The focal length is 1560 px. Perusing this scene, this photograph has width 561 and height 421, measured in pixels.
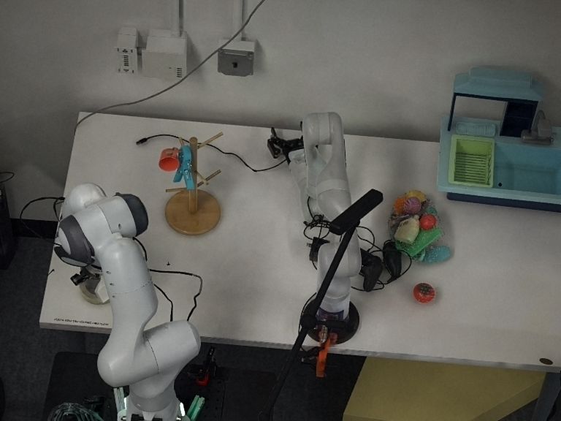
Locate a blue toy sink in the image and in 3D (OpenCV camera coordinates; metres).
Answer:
(522, 158), at (0.728, -0.157, 4.684)

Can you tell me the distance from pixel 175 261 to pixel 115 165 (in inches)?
15.36

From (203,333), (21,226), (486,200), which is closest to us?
(203,333)

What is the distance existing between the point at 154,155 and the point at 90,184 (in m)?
0.947

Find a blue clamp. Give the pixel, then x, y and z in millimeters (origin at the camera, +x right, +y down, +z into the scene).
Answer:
(190, 182), at (-250, -78, 4312)

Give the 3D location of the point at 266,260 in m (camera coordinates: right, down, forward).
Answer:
(-0.039, 0.144, 4.483)

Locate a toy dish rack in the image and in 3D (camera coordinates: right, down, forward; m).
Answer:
[458,145], at (0.532, -0.193, 4.661)

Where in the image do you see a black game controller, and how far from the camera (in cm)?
[369,271], 441.5 cm

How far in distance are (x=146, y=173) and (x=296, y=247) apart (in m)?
0.512

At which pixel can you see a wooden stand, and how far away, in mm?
[204, 212], 4554 mm

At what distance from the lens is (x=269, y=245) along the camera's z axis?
14.807 ft

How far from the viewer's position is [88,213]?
143.73 inches

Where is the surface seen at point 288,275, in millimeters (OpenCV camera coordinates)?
(24, 187, 4456)

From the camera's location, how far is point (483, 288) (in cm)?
446.2

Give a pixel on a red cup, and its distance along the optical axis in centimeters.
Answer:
(168, 159), 434.4 centimeters

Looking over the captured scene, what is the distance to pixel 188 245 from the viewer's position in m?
4.500

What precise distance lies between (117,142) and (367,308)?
934 mm

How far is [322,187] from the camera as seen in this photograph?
4.196 meters

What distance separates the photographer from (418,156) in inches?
186.28

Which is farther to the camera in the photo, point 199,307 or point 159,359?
point 199,307

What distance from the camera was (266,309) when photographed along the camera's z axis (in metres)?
4.386

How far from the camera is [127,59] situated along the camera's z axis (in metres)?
4.471

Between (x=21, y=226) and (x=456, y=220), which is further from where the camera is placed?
(x=21, y=226)
